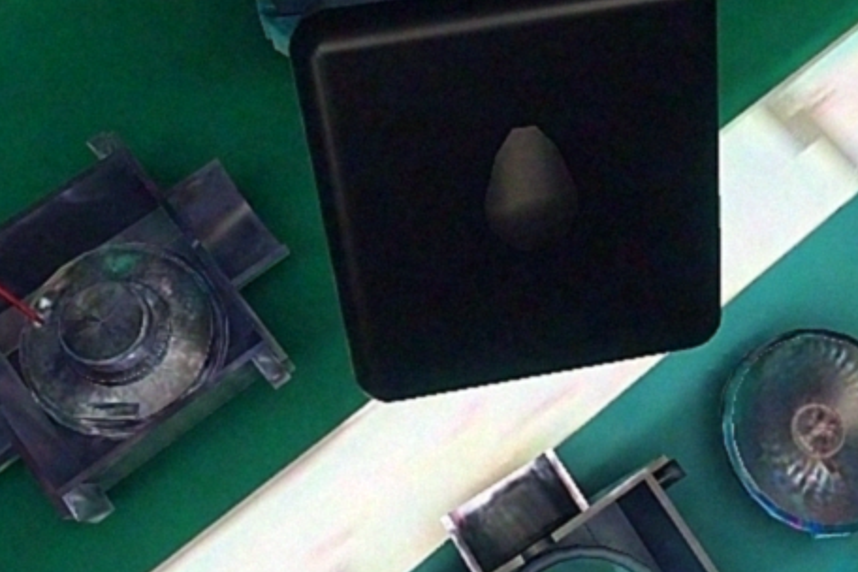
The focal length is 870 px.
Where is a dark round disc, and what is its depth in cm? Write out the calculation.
Pixel: (832, 428)
Edge pixels: (821, 329), (821, 533)
Size in pixels = 533 − 329 = 204 px
Actual size ≈ 4.8 cm
Depth = focal length × actual size ÷ size in pixels = 870 × 4.8 ÷ 204 = 20.5 cm
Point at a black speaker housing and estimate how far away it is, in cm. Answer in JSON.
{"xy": [63, 341], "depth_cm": 19.5}
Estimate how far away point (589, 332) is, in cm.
9.4
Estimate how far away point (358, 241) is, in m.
0.086
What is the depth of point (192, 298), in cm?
21.1
